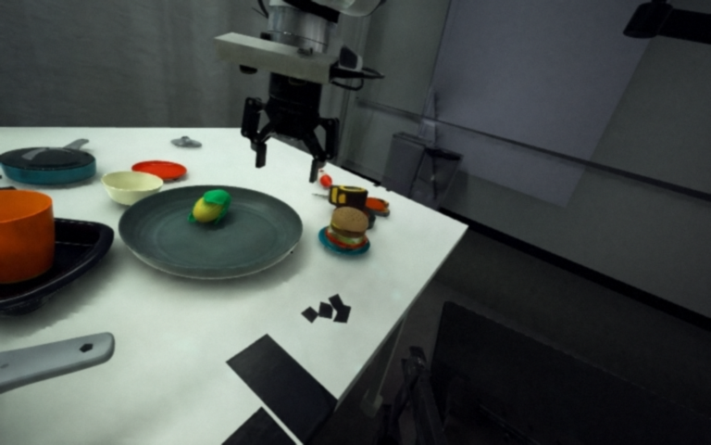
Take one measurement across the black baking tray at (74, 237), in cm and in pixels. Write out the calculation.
True span ≈ 13.1 cm
Opposite edges: (15, 316), (91, 221)
Apparent span = √((91 − 15)² + (316 − 221)²) = 122 px
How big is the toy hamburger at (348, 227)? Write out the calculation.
True span ≈ 7.3 cm
Opposite edges: (341, 246), (357, 209)
Apparent span = √((357 − 341)² + (246 − 209)²) = 40 px
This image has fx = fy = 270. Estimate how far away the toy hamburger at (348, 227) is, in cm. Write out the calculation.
Distance = focal length × true span ÷ apparent span = 270 × 7.3 ÷ 40 = 49.3 cm
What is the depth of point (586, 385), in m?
0.351
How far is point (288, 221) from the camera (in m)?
0.504
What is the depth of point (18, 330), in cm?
25.3
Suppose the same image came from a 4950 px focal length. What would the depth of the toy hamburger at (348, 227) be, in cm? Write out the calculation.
Distance = focal length × true span ÷ apparent span = 4950 × 7.3 ÷ 40 = 903.4 cm
